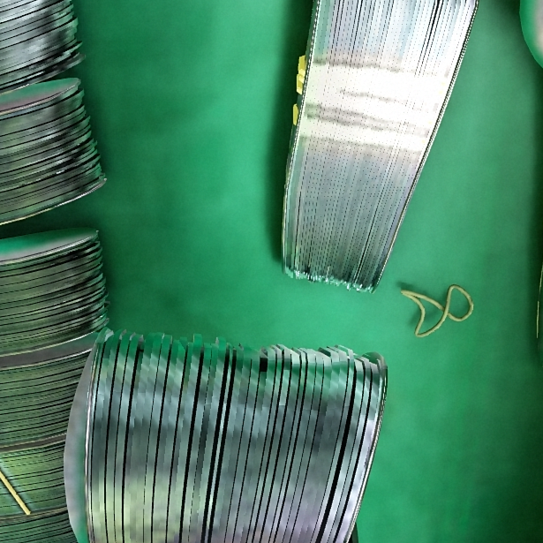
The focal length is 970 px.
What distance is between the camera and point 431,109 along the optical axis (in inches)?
10.52

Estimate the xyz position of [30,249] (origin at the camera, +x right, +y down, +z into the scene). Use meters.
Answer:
(-0.077, -0.007, 0.307)

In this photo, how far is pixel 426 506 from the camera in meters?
0.40

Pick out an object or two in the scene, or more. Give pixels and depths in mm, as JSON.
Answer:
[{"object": "twisted rubber band", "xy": [408, 294], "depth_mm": 324}]

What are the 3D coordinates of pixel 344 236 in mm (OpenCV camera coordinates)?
(22, -11, 296)

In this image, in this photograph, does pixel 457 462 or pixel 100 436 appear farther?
pixel 457 462

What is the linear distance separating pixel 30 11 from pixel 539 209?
0.543ft

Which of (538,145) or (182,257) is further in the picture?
(182,257)

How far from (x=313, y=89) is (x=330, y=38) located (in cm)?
1.6

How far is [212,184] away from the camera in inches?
12.00

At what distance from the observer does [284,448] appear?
0.569 feet

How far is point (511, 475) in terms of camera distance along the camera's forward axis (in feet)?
1.26

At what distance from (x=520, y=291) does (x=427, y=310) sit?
3.2 centimetres

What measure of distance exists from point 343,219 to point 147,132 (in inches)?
2.58

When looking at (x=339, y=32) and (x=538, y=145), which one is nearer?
(x=339, y=32)

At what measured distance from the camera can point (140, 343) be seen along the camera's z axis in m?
0.19

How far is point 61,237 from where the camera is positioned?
0.31m

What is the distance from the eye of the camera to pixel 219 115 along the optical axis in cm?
29.0
